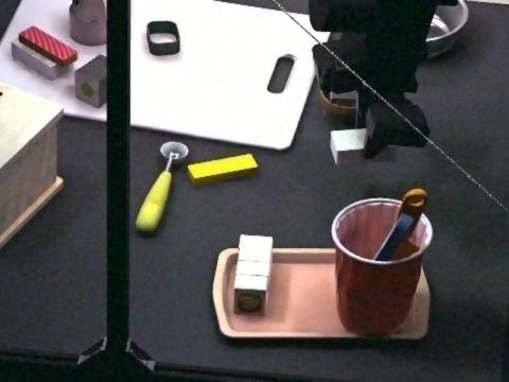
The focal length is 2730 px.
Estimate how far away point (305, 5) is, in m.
3.322
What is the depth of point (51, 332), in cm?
282.9
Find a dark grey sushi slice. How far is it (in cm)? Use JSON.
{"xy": [89, 79], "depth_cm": 310.8}
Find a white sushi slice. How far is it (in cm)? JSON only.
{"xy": [243, 268], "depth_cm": 286.0}
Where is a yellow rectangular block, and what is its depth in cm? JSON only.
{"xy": [215, 168], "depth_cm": 304.4}
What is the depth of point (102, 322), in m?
2.846
